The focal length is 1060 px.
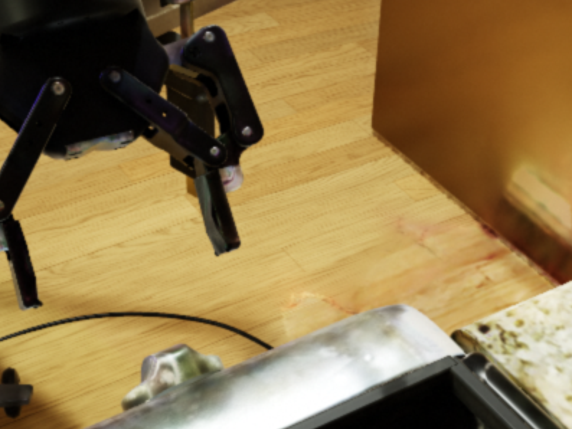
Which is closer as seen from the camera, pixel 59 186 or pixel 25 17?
pixel 25 17

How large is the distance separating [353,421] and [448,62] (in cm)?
167.4

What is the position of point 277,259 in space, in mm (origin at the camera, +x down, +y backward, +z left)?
(86, -2006, 16)

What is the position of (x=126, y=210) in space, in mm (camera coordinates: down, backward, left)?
(-7, -2114, 318)

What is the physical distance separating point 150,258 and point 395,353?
1.558m

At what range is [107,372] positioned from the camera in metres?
1.761

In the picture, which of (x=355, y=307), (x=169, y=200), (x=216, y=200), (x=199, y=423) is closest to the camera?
(x=199, y=423)

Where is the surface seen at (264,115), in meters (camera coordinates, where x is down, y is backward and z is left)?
(-0.226, -2.431, 0.049)

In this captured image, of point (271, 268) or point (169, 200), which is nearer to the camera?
point (271, 268)

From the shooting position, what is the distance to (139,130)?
1.585 feet

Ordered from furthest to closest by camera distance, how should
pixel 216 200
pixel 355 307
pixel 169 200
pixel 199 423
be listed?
pixel 169 200 → pixel 355 307 → pixel 216 200 → pixel 199 423

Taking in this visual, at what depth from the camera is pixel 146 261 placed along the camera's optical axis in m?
1.991

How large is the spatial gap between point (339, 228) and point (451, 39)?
423mm

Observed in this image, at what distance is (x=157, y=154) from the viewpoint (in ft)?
7.463

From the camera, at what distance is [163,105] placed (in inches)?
18.88

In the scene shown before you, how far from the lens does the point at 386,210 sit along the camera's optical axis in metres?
2.145

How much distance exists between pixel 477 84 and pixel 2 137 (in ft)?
3.404

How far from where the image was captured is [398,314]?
0.496m

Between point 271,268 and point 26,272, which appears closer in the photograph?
point 26,272

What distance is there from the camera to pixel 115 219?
6.860ft

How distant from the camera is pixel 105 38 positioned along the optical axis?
482 millimetres

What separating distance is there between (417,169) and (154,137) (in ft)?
5.930

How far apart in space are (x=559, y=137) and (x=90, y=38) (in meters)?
1.463
